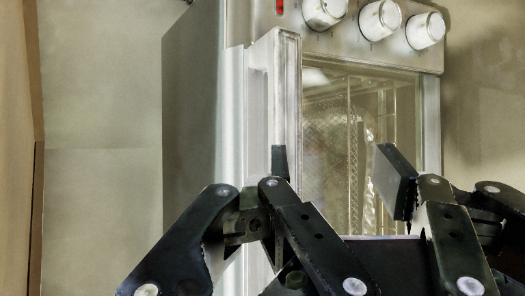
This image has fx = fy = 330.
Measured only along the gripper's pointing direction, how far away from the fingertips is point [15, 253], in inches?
5.6 inches
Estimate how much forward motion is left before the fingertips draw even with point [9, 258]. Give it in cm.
10.8 centimetres
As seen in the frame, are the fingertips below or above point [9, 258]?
Above
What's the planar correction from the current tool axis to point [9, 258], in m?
Left 0.303 metres; down 0.173 metres
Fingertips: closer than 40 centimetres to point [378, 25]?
Yes
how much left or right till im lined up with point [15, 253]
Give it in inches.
Left 12.9 inches
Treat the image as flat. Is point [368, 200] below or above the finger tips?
Below
